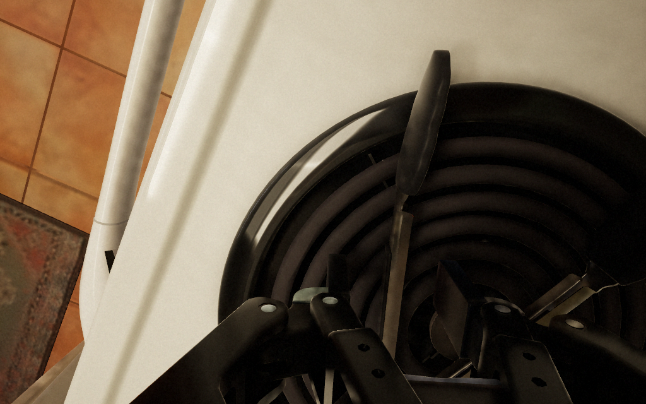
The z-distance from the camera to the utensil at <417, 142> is 5.5 inches.
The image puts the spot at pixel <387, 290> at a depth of 6.7 inches.
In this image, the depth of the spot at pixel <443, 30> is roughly 6.6 inches.
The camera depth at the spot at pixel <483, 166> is 6.8 inches.
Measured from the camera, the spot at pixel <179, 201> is 7.2 inches away.
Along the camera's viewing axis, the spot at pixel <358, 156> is 7.4 inches out.
